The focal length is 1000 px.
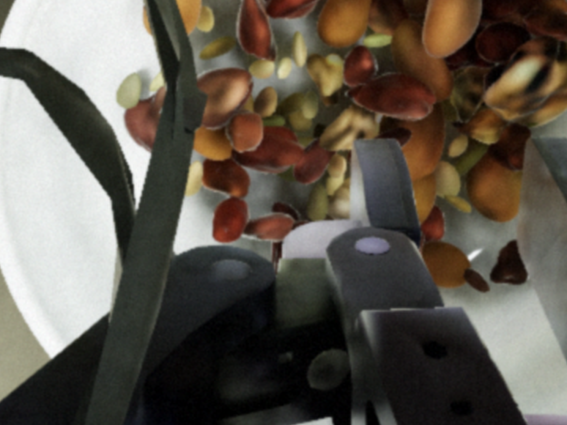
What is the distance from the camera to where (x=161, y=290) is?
71mm

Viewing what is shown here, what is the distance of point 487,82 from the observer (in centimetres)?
24.3

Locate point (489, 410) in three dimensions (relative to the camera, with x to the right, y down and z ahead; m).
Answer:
(0.019, 0.018, 0.094)

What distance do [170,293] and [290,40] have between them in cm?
14.2

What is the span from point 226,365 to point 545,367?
148mm

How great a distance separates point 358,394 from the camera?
11.1 cm

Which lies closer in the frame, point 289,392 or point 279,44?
point 289,392

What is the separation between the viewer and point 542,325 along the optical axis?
0.849 feet

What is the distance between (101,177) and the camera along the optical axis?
0.268 feet

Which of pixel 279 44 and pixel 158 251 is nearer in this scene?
pixel 158 251

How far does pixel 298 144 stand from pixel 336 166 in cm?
1.2

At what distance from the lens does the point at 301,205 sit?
0.270 metres

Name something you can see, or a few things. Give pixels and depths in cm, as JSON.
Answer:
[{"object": "almond", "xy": [334, 22], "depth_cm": 24.2}, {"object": "dried fruit", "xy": [318, 155], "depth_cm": 25.2}]

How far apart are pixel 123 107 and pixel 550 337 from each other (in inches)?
4.77

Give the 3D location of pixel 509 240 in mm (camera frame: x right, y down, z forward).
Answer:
(60, 7, 269)

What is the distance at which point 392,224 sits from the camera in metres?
0.140

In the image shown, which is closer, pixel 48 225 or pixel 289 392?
pixel 289 392

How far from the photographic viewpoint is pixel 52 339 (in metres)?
0.220
